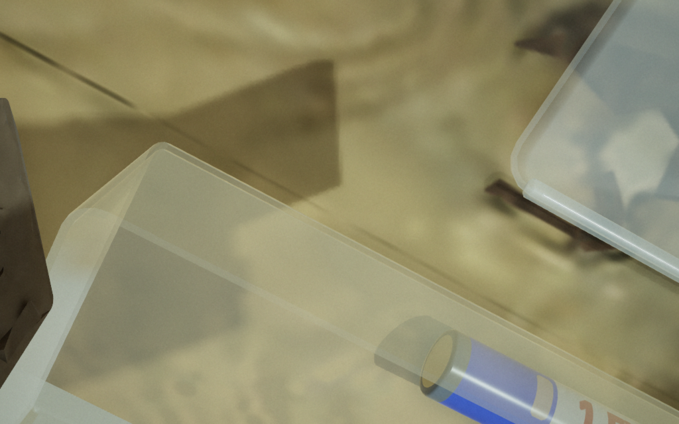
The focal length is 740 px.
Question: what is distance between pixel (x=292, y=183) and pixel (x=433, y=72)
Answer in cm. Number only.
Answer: 3

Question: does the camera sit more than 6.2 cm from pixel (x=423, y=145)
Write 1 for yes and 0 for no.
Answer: 1

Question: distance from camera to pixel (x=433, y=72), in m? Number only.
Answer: 0.13

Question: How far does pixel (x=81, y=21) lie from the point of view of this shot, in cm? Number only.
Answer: 13

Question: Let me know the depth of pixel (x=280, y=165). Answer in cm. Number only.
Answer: 14

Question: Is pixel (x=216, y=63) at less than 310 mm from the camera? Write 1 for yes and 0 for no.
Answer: 1

